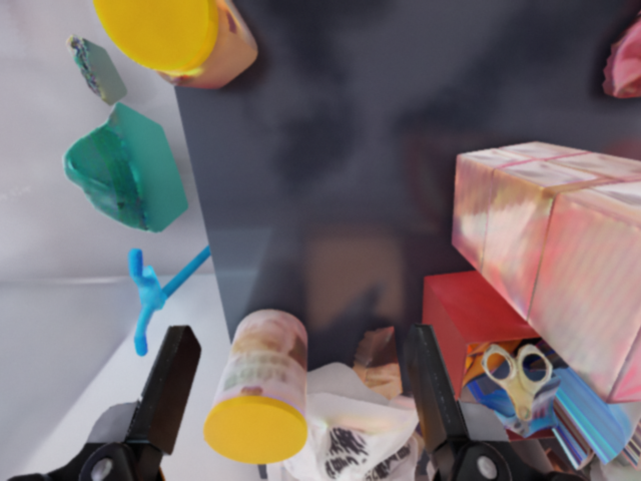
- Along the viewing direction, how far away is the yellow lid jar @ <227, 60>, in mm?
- 193 mm
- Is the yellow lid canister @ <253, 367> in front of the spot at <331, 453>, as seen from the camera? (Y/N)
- Y
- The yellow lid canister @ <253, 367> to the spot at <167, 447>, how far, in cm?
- 20.9 cm
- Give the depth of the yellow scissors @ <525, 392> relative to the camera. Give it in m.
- 0.262 m
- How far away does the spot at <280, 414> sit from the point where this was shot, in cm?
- 26.1 cm
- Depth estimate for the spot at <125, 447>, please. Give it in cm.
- 7.6 cm
